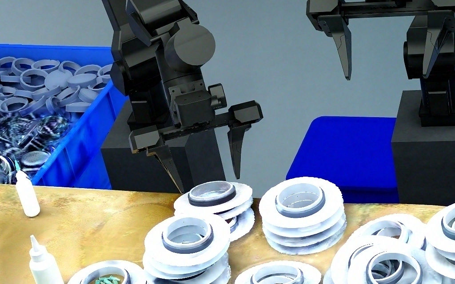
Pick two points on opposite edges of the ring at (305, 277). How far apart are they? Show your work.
Real span ≈ 10.2 cm
Opposite edges: (242, 272), (319, 272)
Span in pixels = 319 - 242 = 77 px
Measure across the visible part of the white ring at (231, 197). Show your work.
Real span ≈ 11.2 cm
Opposite edges: (173, 203), (252, 190)
Span in pixels = √((252 - 173)² + (203 - 190)²) = 80 px
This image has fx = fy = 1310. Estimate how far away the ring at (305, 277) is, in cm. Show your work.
Depth = focal length · real span / span in pixels = 1310 · 10.2 / 77 = 173.5 cm
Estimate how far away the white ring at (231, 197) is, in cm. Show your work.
Depth = focal length · real span / span in pixels = 1310 · 11.2 / 80 = 183.4 cm
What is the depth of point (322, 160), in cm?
231.2
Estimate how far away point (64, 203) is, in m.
1.944
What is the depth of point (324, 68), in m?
3.388
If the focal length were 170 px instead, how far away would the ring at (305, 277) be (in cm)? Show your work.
Depth = focal length · real span / span in pixels = 170 · 10.2 / 77 = 22.5 cm
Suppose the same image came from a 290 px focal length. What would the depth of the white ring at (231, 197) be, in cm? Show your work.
Depth = focal length · real span / span in pixels = 290 · 11.2 / 80 = 40.6 cm
